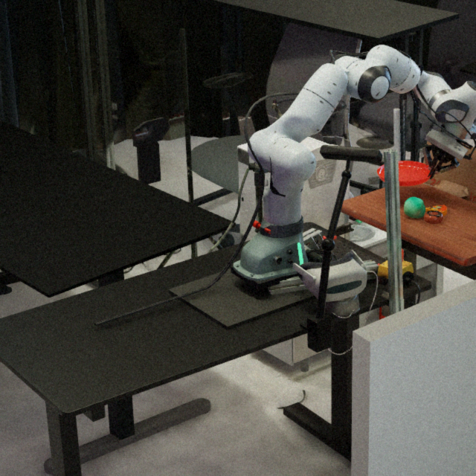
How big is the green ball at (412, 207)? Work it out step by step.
Real size: about 6.8 cm
Edges: (404, 207), (425, 207)
Size in the image = 425 - 404 = 21 px
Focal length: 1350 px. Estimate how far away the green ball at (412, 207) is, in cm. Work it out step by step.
Depth = focal length * real size / size in the image = 1350 * 6.8 / 21 = 437.1 cm
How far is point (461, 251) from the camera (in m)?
4.06
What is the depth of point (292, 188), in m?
3.83
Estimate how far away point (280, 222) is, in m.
3.89
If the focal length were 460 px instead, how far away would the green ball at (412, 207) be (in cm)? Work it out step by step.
Depth = focal length * real size / size in the image = 460 * 6.8 / 21 = 149.0 cm
